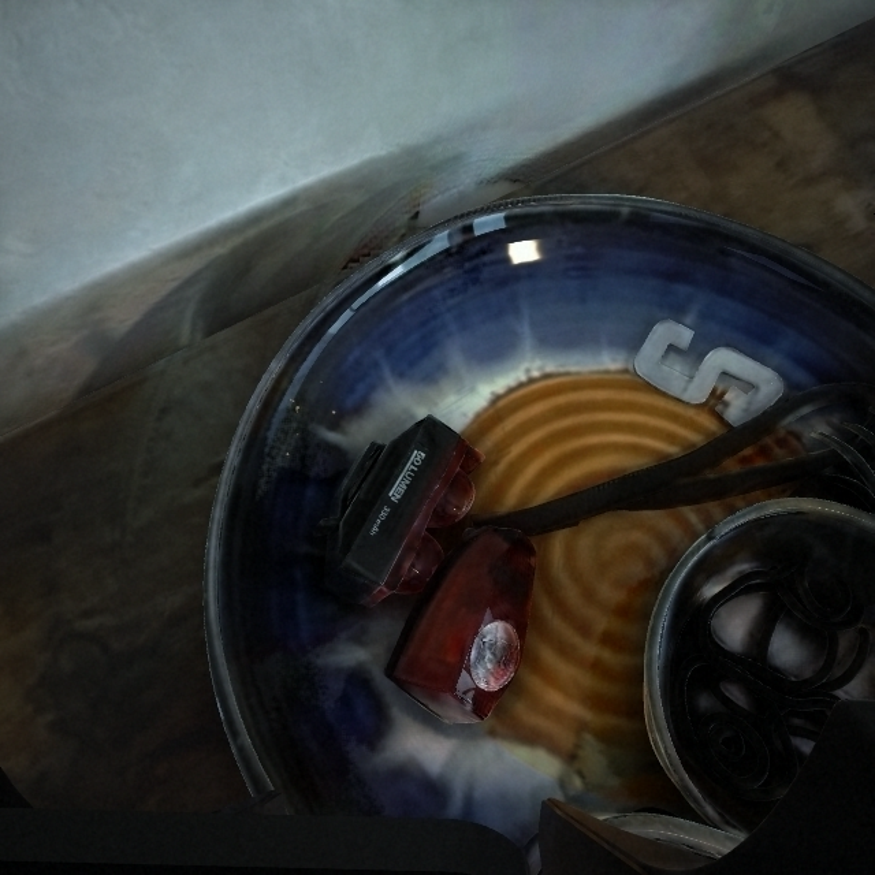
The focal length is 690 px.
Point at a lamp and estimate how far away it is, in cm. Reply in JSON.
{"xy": [429, 494], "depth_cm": 22.0}
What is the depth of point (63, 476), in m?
0.27
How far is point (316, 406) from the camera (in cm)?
25.2
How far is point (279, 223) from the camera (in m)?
0.29
